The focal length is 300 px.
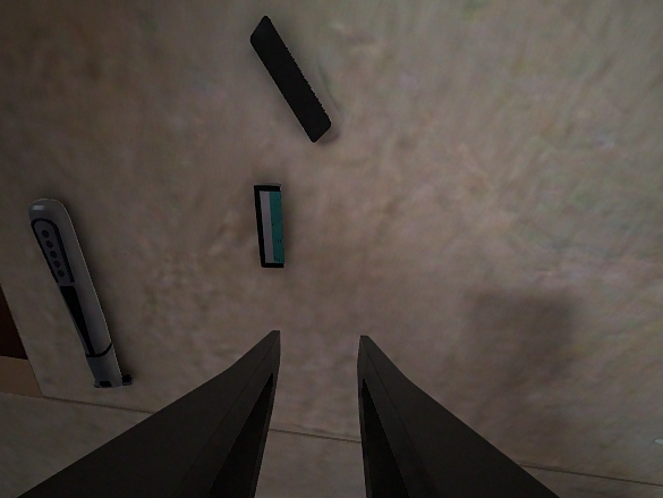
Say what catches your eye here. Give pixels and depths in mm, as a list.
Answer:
- razor cartridge [266,221]: 128 mm
- small black bar [282,58]: 97 mm

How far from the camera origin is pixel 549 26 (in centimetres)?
9.6

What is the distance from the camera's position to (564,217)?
130 millimetres

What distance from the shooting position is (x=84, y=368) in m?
0.18

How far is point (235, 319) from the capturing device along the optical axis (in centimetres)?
16.2

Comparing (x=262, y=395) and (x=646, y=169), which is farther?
(x=646, y=169)

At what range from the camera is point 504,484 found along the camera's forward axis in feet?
0.14

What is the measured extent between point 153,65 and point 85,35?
0.02 m

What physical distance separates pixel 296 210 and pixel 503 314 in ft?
0.40

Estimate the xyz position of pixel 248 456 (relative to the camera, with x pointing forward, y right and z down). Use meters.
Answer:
(0.084, -0.023, 0.058)

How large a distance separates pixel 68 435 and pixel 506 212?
321mm

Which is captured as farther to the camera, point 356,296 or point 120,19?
point 356,296

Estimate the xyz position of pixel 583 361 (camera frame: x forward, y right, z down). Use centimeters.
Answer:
(17.4, 14.5, 6.4)

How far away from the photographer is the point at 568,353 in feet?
0.56

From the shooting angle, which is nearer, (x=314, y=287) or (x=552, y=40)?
(x=552, y=40)

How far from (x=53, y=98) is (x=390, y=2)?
12.6 centimetres

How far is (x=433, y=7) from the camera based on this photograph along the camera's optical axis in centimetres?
9.4

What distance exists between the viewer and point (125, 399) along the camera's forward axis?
0.649 feet
